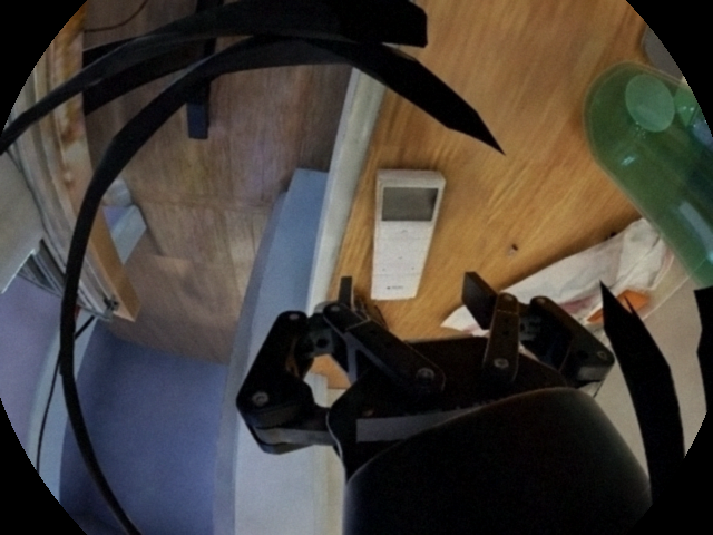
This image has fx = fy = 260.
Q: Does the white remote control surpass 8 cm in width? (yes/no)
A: no
